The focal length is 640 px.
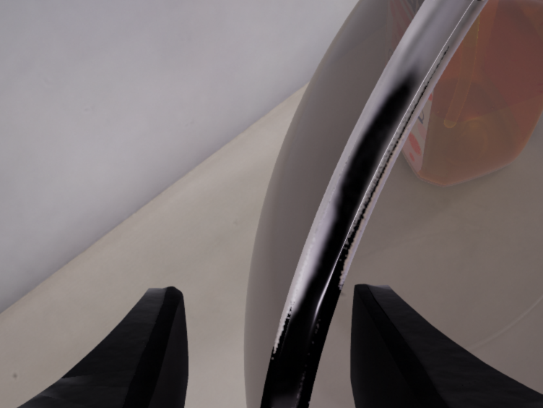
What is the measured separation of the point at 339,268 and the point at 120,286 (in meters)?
0.362

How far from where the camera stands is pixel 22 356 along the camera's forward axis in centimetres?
40.2

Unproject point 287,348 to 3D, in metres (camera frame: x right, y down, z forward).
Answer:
(0.002, 0.016, 0.072)

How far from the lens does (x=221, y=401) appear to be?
37.3cm

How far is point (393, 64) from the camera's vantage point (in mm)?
66

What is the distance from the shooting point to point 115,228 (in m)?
0.432

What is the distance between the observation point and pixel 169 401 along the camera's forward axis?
0.328 feet

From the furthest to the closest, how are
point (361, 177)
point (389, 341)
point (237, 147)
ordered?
point (237, 147) > point (389, 341) > point (361, 177)

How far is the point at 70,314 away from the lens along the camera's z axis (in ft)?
1.345

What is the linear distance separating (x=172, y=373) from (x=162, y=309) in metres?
0.011

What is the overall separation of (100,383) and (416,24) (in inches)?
2.33

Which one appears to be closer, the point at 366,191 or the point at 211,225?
the point at 366,191

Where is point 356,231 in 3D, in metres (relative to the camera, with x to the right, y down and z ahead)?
(0.009, 0.003, 0.069)

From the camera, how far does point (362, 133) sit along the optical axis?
6.7 cm

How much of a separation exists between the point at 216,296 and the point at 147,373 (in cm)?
31.7

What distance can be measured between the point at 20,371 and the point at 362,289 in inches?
13.47

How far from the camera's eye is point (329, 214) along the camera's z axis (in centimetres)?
6.9

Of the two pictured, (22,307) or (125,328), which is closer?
(125,328)

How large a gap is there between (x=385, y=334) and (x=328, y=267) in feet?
0.107

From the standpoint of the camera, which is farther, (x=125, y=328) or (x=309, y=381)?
(x=125, y=328)

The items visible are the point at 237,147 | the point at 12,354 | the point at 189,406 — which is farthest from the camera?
the point at 237,147

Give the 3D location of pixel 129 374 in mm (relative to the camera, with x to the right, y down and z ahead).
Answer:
(-19, 23, 86)

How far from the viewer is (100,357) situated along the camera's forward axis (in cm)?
9.1
